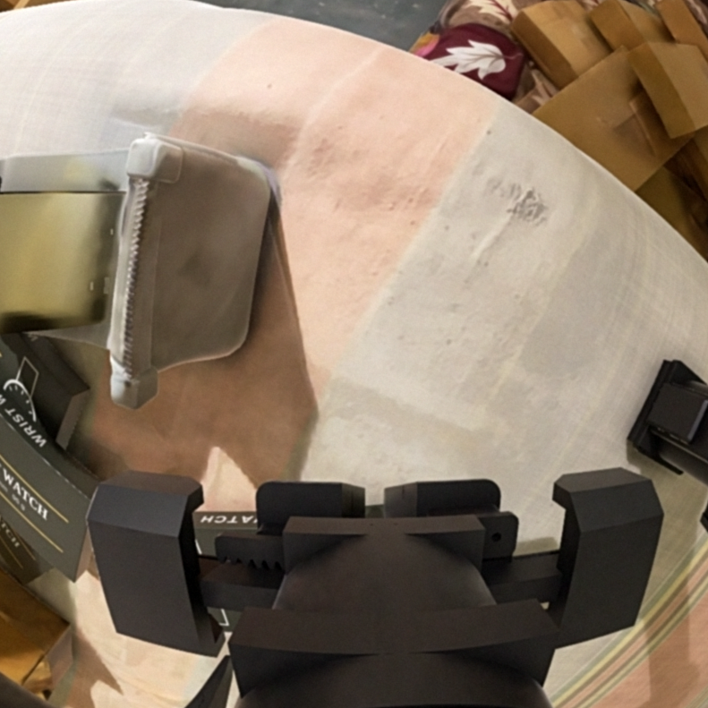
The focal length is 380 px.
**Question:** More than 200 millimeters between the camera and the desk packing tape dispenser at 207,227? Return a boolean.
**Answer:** false

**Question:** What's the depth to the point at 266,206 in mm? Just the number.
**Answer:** 169

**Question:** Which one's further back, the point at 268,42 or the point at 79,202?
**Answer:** point at 268,42

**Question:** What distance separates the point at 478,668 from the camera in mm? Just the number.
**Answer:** 37

